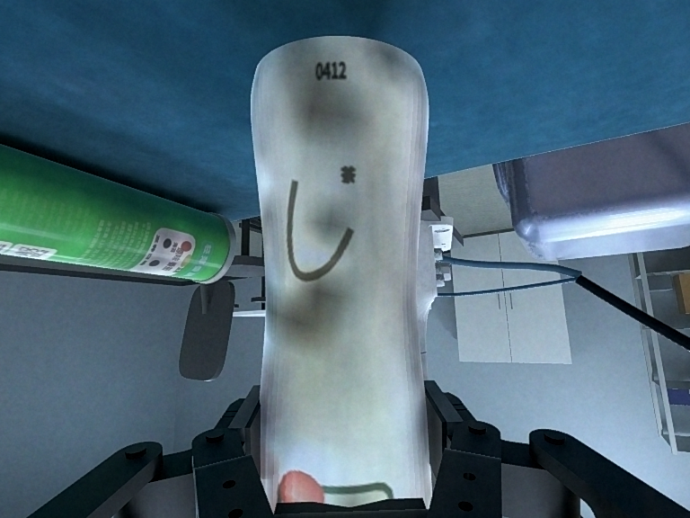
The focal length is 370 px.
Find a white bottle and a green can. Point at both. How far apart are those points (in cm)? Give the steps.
White bottle: pixel (319, 294), depth: about 10.8 cm
Green can: pixel (145, 227), depth: about 27.7 cm
Offset across the image: about 14.6 cm
Depth offset = 27.7 - 10.8 = 16.9 cm
Distance = sqrt(offset across the image^2 + depth offset^2) = sqrt(14.6^2 + 16.9^2) = 22.3 cm
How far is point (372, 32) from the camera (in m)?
0.151
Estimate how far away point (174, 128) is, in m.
0.218
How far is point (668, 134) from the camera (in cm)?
35.8
